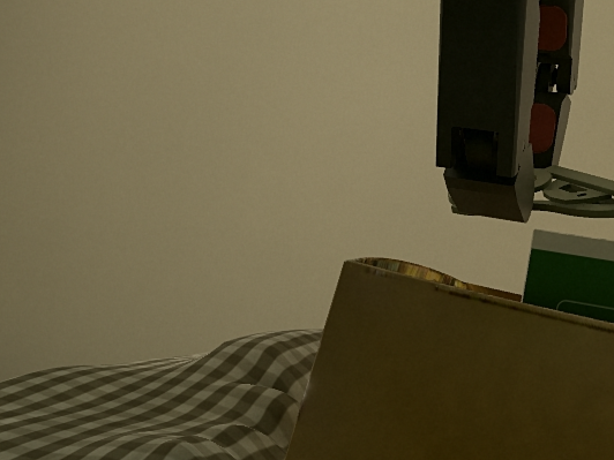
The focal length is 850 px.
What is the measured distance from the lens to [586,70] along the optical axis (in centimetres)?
213.6

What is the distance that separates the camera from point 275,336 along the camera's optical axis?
1.884 ft

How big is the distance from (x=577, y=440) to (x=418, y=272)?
0.182m

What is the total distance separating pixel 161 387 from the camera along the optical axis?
1.637ft

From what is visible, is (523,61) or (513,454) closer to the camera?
(513,454)

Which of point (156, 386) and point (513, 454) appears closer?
point (513, 454)

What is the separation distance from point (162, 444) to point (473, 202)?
0.652ft

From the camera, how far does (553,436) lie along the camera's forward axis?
0.345 metres

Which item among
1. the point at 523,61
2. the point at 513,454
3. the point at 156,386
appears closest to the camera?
the point at 513,454

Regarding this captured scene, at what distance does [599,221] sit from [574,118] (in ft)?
0.914

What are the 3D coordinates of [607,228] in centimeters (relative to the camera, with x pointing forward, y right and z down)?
(209.8, 76.6, -0.3)

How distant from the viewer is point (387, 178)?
238.7cm

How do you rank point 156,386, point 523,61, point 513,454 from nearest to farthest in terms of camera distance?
point 513,454, point 523,61, point 156,386

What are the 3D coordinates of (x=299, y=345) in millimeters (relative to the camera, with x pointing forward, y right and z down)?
(570, -4, 76)

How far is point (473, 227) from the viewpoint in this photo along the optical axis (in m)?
2.263

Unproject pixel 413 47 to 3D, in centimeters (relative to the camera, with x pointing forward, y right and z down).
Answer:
(236.4, 30.2, -51.1)

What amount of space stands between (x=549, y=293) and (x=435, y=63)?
6.701 ft

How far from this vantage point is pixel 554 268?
365 mm

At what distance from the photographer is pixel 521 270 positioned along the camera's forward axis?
2199 millimetres

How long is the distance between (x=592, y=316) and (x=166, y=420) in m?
0.224

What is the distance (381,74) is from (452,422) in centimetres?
211.4

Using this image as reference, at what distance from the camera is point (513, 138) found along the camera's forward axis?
0.398 meters
